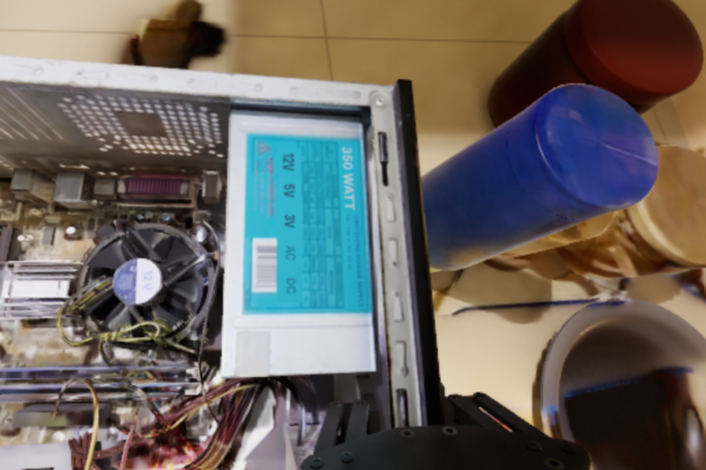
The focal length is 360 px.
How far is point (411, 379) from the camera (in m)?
0.158
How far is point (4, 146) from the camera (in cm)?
26.4
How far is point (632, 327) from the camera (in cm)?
35.6
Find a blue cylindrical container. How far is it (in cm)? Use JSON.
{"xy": [468, 194], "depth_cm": 22.2}
